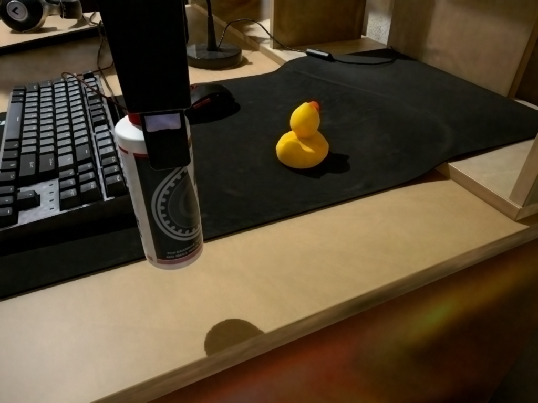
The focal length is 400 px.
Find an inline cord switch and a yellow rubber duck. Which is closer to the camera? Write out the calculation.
Inline cord switch: pixel (320, 53), depth ~ 75.3 cm
Yellow rubber duck: pixel (304, 133), depth ~ 47.3 cm
Compare the depths: 47.3 < 75.3
Answer: yellow rubber duck
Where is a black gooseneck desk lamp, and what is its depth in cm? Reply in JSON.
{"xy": [200, 52], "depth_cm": 80.0}
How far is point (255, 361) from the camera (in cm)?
33.0
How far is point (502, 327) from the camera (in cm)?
57.2
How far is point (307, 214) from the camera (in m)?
0.420
